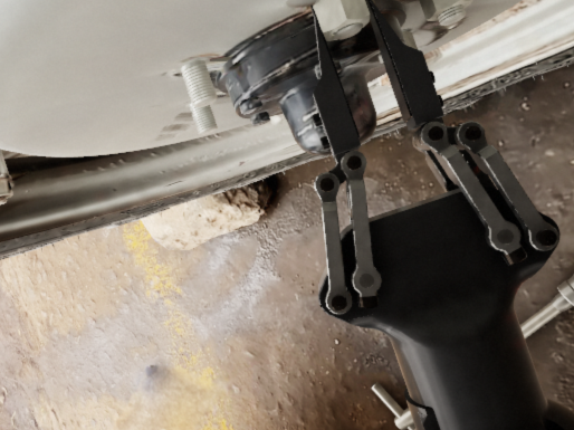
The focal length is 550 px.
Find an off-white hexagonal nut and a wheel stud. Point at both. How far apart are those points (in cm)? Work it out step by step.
Off-white hexagonal nut: at (351, 3), depth: about 21.3 cm
Wheel stud: at (198, 67), depth: about 25.2 cm
Difference in the image plane: about 6.4 cm
Depth difference = 25.2 - 21.3 = 3.9 cm
Straight-line distance = sqrt(difference in the image plane^2 + depth difference^2) = sqrt(6.4^2 + 3.9^2) = 7.5 cm
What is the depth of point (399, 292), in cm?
21.2
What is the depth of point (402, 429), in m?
0.711
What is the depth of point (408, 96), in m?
0.209
